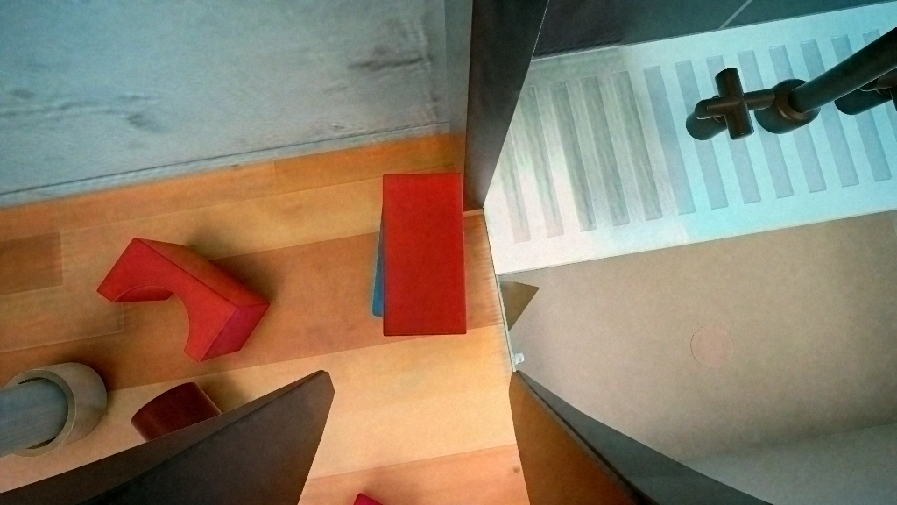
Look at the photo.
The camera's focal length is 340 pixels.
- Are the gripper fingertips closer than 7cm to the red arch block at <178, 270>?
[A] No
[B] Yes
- [A] No
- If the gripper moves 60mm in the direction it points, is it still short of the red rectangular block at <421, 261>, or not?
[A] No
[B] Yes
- [A] No
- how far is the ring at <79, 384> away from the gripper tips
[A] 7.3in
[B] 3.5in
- [A] 7.3in
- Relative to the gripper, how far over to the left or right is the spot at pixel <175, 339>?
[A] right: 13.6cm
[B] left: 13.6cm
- [B] left: 13.6cm
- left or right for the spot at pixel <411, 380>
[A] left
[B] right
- [A] left
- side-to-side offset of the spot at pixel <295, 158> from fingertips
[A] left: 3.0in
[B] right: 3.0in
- [A] left: 3.0in
